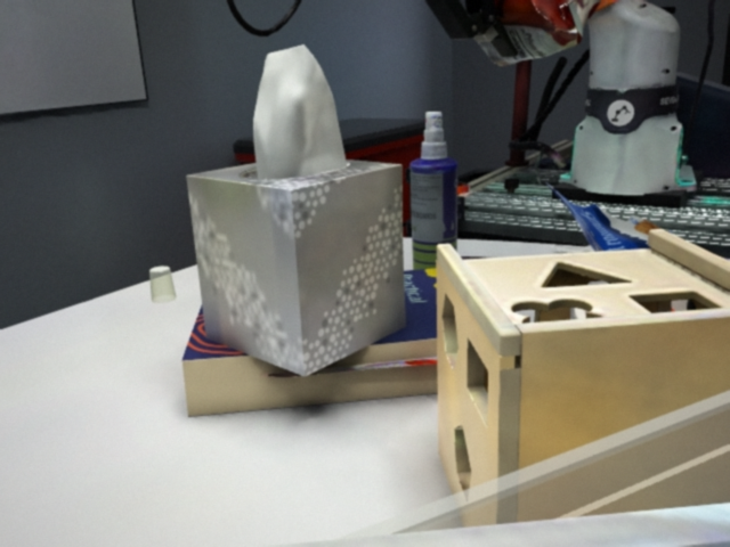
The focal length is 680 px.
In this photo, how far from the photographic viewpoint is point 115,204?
2.034m

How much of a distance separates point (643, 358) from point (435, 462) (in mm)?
194

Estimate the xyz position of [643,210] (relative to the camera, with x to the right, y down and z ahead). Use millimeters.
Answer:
(365, -83, 895)

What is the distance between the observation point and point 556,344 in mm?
276

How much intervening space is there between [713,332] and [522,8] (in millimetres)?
351

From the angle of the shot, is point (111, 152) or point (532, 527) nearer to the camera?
point (532, 527)

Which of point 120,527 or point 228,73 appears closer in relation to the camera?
point 120,527

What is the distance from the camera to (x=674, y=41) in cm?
87.8

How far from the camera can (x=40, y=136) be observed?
1817 millimetres

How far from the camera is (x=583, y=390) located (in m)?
0.284

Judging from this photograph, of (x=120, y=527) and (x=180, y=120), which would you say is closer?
(x=120, y=527)

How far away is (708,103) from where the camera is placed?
1.062m

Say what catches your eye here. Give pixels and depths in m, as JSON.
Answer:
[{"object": "purple spray bottle", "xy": [432, 196], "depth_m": 0.725}, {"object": "silver tissue box", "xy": [273, 246], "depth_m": 0.450}, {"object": "white tissue", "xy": [305, 139], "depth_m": 0.466}]

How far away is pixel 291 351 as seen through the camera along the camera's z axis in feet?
1.528

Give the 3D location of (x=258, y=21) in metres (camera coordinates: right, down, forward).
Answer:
(-0.374, -0.886, 2.397)

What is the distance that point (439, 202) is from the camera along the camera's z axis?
2.385ft

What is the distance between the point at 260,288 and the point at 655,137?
0.654 meters

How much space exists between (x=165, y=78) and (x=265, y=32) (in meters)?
1.699
